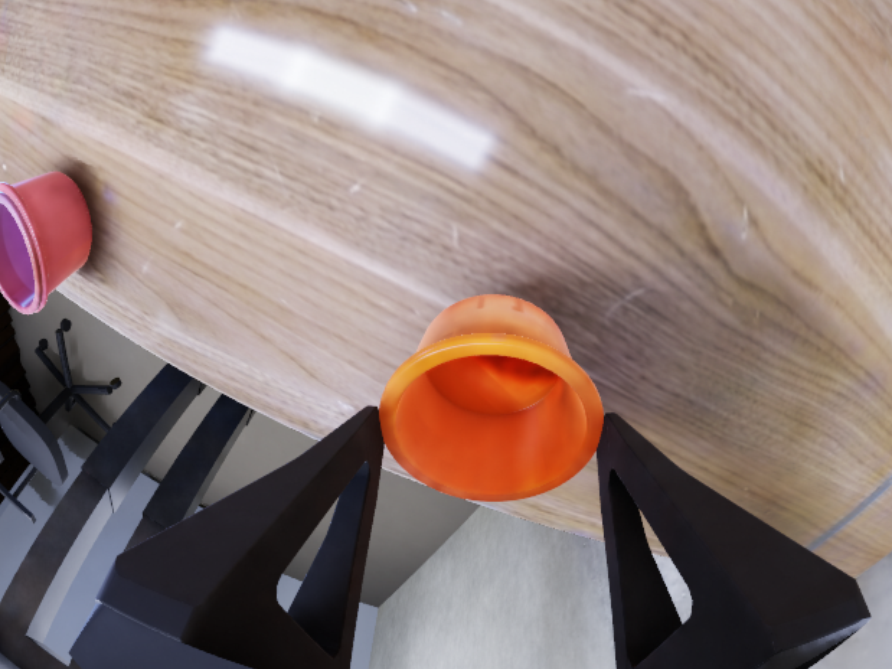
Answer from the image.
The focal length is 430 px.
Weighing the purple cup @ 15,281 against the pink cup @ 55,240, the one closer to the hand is the pink cup.
